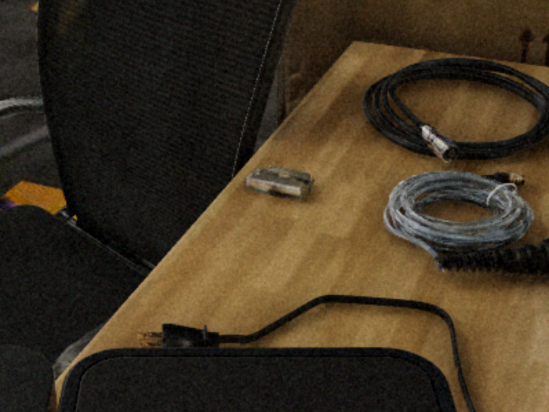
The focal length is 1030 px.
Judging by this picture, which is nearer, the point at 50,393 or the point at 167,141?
the point at 50,393

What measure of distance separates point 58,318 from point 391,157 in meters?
0.454

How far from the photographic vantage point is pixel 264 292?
0.912 meters

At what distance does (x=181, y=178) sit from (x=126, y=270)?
0.549 feet

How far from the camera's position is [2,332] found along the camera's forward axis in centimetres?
123.0

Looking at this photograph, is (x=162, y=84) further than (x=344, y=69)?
No

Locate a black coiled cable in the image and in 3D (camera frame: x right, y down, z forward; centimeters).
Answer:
[421, 138], at (16.5, -7.6, 117.5)

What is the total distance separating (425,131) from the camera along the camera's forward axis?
115.6 centimetres

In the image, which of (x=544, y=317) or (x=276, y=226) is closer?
(x=544, y=317)

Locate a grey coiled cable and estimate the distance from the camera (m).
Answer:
(465, 193), 1.051 m

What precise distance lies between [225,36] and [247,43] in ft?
0.116

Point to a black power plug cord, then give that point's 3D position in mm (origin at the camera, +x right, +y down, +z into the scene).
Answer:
[167, 336], at (-85, 104, 808)

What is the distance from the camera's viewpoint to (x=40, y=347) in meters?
1.206

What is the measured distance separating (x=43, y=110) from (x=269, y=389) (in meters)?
1.272

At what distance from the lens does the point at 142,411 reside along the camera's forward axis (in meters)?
0.303

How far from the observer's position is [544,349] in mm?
852

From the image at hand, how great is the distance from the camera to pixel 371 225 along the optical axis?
102.2cm

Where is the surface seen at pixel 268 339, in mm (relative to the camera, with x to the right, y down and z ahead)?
(-5, 111, 851)

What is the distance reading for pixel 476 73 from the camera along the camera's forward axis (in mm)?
1337

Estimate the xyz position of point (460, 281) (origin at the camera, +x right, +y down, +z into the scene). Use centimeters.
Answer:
(16.7, 6.8, 93.7)
